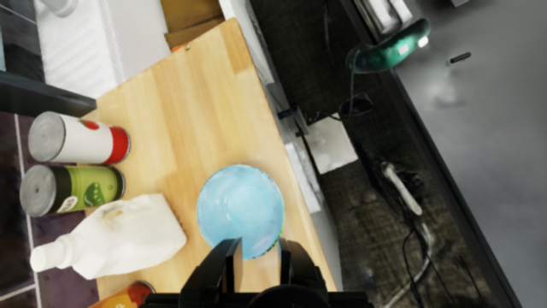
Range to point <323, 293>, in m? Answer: 0.081
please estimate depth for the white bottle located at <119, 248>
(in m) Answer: 0.143
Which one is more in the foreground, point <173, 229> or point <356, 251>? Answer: point <173, 229>
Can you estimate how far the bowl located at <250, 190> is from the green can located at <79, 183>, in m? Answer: 0.154
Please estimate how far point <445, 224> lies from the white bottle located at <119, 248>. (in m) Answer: 0.783
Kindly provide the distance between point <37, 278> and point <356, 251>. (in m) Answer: 0.709
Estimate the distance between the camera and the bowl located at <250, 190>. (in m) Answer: 0.181
